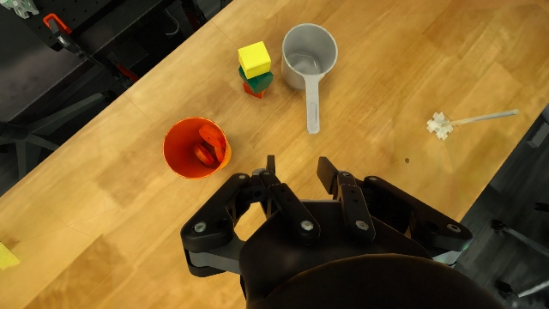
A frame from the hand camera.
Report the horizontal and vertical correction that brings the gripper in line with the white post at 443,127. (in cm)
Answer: Right 30.9 cm; up 0.3 cm
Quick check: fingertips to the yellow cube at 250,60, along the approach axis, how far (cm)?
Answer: 7.7 cm
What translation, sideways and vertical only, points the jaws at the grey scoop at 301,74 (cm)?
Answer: Right 2.2 cm; up 9.3 cm
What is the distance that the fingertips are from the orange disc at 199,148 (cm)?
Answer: 15.1 cm
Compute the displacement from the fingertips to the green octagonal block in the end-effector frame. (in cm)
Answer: Left 3.3 cm; up 8.1 cm; forward 11.3 cm
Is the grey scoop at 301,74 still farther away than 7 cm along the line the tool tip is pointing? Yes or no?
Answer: Yes
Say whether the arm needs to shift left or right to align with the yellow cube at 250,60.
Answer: Left
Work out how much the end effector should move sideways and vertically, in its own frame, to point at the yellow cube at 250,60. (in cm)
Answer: Left 5.0 cm; up 10.5 cm
